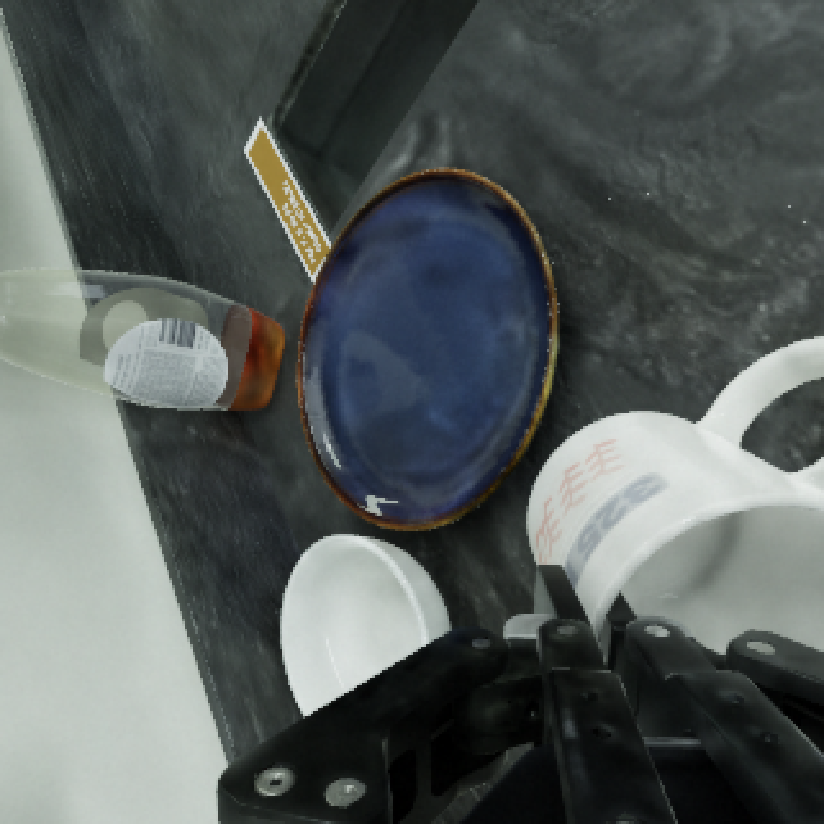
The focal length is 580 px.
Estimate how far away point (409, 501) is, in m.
0.38
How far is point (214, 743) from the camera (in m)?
0.36
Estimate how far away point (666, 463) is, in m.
0.16
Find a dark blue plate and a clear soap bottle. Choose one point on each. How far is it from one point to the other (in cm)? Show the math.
Dark blue plate: at (401, 288), depth ≈ 39.1 cm
Clear soap bottle: at (139, 327), depth ≈ 39.9 cm
Gap in the image plane ≈ 18.1 cm
Depth gap = 39.9 - 39.1 = 0.8 cm
Total distance = sqrt(gap in the image plane^2 + depth gap^2) = sqrt(18.1^2 + 0.8^2) = 18.1 cm
